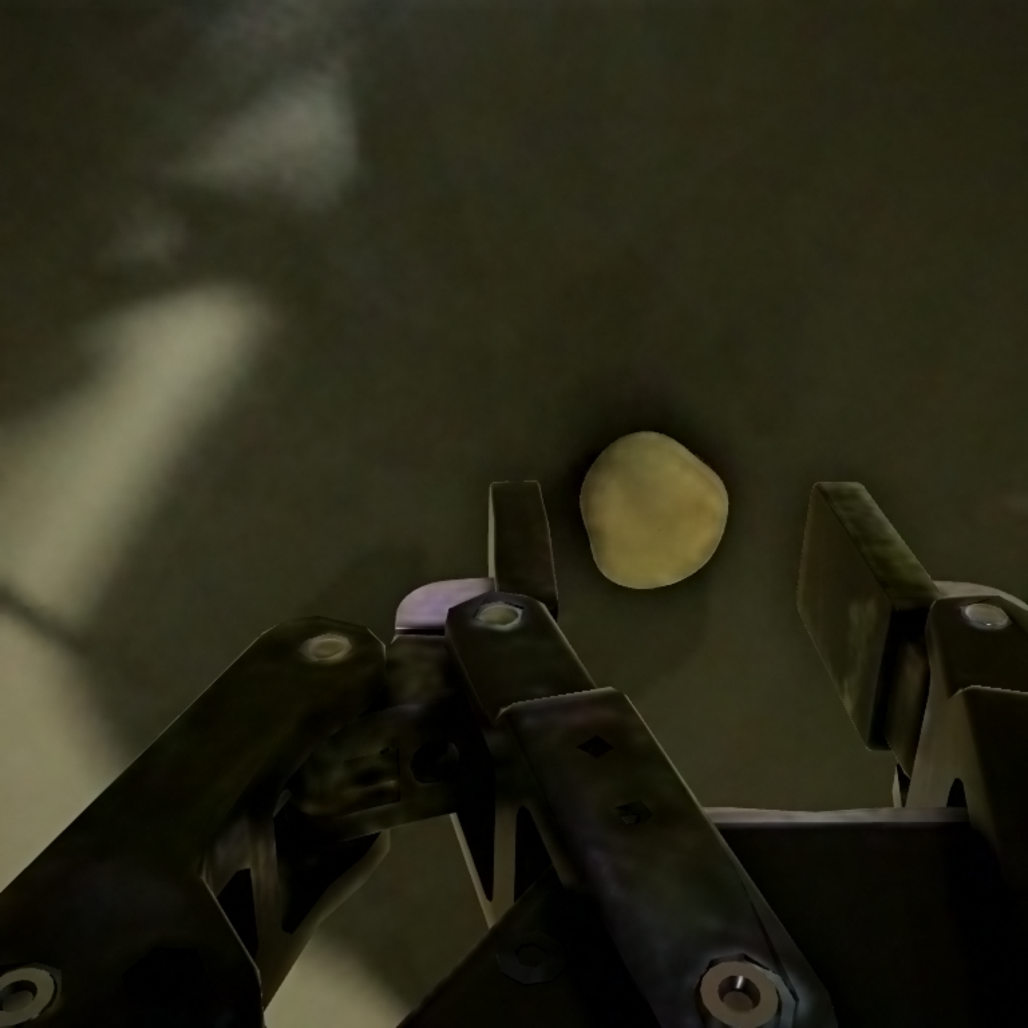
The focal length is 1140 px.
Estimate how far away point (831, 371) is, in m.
0.177
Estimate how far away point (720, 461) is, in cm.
18.3
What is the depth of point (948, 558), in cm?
19.1
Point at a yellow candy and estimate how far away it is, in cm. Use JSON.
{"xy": [636, 486], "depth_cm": 17.3}
